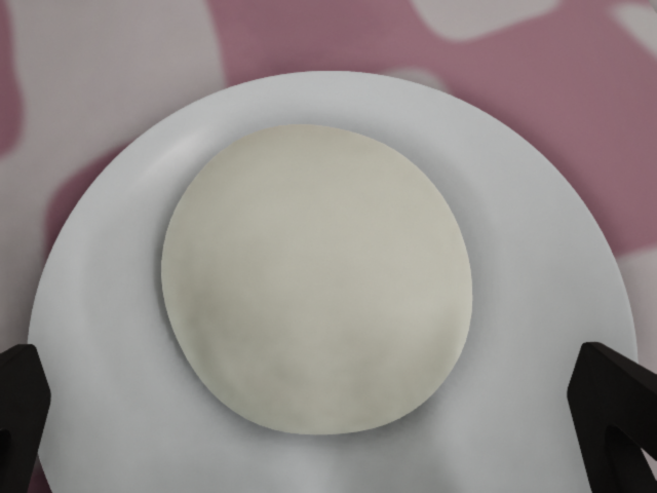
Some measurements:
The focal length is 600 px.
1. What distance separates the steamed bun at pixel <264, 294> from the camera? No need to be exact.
14 centimeters
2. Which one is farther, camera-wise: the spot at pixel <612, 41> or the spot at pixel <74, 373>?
The spot at pixel <612, 41>
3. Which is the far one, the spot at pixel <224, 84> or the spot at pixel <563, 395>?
The spot at pixel <224, 84>
